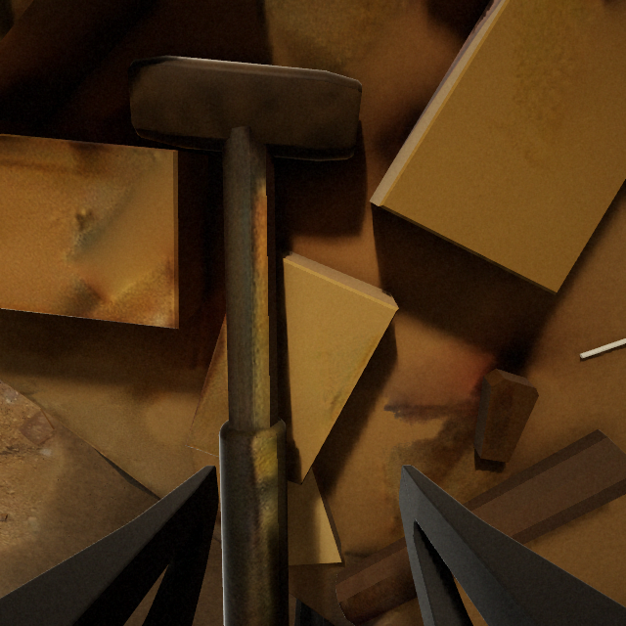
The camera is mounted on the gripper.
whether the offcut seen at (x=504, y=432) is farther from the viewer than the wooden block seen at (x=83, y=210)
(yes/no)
Yes.
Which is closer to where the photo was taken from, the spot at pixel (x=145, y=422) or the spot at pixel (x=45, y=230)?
spot at pixel (x=45, y=230)
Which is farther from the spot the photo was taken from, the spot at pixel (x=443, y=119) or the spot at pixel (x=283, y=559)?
spot at pixel (x=283, y=559)
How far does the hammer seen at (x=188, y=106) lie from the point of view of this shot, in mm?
150
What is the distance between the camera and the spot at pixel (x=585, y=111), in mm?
137
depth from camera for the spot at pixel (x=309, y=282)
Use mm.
180
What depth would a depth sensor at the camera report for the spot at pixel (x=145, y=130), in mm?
156
